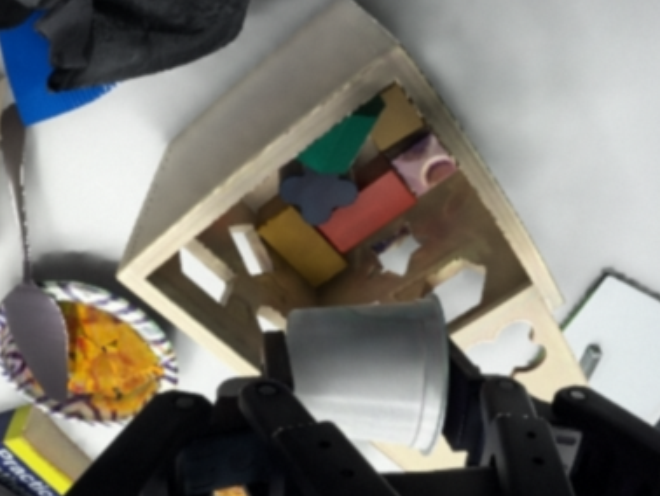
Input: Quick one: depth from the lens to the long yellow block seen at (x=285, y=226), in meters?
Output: Approximately 0.325 m.
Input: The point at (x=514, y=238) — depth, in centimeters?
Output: About 21.2 cm from the camera.
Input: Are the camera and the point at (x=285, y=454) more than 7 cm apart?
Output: yes
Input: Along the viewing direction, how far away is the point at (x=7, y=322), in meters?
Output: Approximately 0.337 m.
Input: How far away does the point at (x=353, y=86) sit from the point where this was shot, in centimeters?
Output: 17.4 cm or so.
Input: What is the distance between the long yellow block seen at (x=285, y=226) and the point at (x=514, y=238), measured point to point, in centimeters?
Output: Best guess: 15.1 cm.
